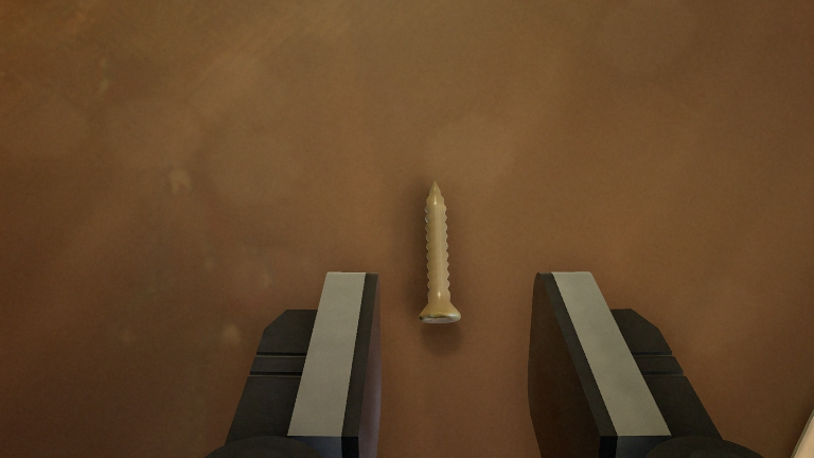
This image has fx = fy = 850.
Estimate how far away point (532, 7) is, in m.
0.158
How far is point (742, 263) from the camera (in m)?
0.149
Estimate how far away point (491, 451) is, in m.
0.143
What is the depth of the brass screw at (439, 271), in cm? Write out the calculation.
True span ≈ 2.4 cm
Edges: (439, 188), (439, 323)
Span in the image = 323 - 188 = 135 px
Distance = focal length · true span / span in the image = 850 · 2.4 / 135 = 15.1 cm
